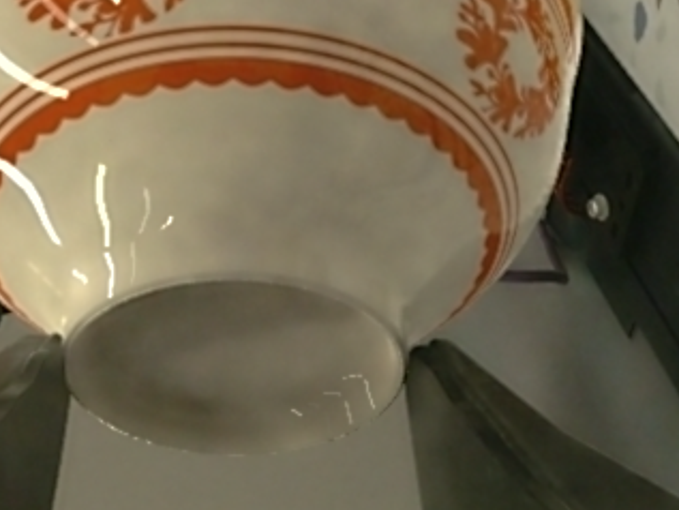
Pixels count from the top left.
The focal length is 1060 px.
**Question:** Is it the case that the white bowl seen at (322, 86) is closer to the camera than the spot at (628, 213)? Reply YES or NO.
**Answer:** YES

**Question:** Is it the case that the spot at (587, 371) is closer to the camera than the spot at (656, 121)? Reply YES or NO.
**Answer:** NO

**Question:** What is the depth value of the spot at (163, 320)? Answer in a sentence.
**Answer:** It's roughly 147 millimeters from the lens.

